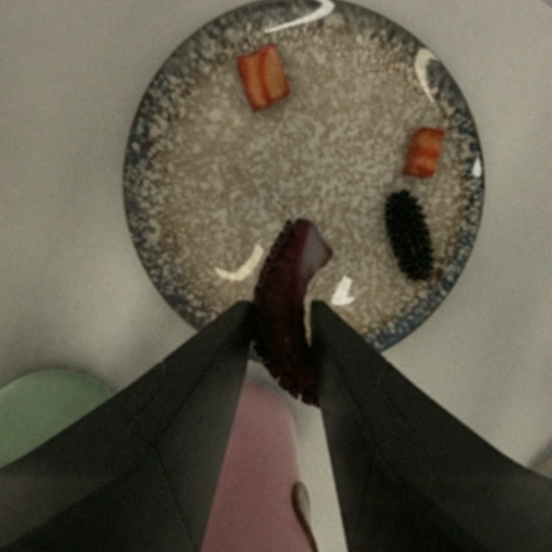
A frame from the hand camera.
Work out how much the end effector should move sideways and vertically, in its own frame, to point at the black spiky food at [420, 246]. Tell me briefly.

You'd move 0.105 m right and 0.016 m down.

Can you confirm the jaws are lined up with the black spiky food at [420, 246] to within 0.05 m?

Nope

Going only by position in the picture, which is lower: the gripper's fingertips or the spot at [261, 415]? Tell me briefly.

In the picture, the spot at [261, 415] appears lower than the gripper's fingertips.

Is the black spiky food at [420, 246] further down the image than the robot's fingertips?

Nope.

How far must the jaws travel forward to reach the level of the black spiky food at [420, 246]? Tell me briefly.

About 0.108 m along the axis.

